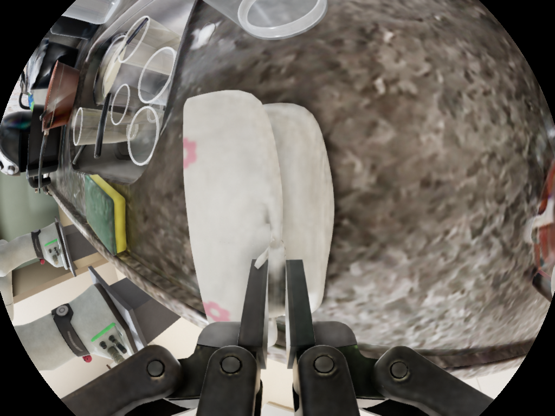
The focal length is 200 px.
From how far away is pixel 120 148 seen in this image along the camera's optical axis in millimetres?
411

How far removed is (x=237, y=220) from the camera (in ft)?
0.282

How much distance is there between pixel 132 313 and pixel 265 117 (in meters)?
0.420

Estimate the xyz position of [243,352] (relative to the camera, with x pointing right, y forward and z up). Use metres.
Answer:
(-0.008, 0.038, -0.034)

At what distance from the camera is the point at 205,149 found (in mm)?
85

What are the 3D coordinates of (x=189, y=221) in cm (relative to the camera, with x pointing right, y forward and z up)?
(-4.5, 9.6, -0.7)

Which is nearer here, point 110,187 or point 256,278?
point 256,278

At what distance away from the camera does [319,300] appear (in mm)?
120

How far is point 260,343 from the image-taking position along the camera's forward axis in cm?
4.3

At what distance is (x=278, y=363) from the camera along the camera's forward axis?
1269 millimetres

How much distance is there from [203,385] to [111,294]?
1.474 feet

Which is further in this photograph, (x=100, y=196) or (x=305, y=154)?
(x=100, y=196)

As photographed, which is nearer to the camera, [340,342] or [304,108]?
[340,342]

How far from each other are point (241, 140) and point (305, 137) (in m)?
0.041

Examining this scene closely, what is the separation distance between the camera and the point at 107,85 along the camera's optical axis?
10.82 inches

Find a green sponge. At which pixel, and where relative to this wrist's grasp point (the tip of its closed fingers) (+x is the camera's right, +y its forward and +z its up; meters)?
(100, 215), offset (-0.224, 0.102, 0.020)

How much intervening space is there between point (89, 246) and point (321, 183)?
1.062 m

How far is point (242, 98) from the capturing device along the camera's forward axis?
74mm
